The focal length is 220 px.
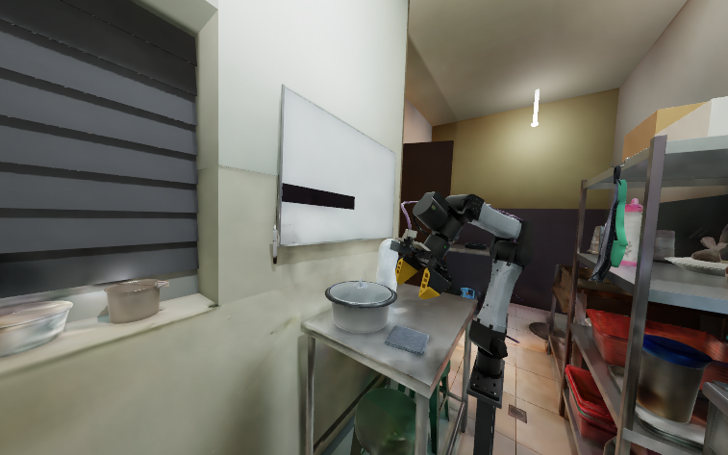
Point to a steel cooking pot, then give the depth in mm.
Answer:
(370,316), 834 mm

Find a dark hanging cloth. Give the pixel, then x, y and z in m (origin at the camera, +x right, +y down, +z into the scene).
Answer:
(608, 258), at (0.903, 0.117, 0.799)

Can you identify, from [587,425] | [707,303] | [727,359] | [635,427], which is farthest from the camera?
[587,425]

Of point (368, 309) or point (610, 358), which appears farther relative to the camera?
point (610, 358)

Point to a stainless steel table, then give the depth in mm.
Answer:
(452,310), 1085 mm

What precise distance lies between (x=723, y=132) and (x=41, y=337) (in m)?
1.78

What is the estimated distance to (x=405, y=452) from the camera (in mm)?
765

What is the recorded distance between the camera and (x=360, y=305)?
806 mm

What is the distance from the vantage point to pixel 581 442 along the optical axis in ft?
3.46

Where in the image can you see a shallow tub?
[14, 327]

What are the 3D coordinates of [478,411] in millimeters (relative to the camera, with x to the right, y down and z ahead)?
(344, 550, 643)

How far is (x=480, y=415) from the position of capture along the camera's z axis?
0.64m

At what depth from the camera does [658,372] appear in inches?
28.12

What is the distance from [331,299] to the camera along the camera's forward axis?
855 mm

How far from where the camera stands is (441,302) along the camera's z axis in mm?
1180

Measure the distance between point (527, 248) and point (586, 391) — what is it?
140.6cm

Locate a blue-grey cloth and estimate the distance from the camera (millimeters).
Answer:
(397, 341), 782 millimeters

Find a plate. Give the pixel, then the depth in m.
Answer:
[691, 266], 0.885 m

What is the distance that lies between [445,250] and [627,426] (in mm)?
860

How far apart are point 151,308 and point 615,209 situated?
1572 mm

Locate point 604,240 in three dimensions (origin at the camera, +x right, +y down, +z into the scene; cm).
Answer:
(92.3, 5.1, 83.1)

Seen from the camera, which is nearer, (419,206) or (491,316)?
(419,206)

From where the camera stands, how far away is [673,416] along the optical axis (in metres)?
0.69
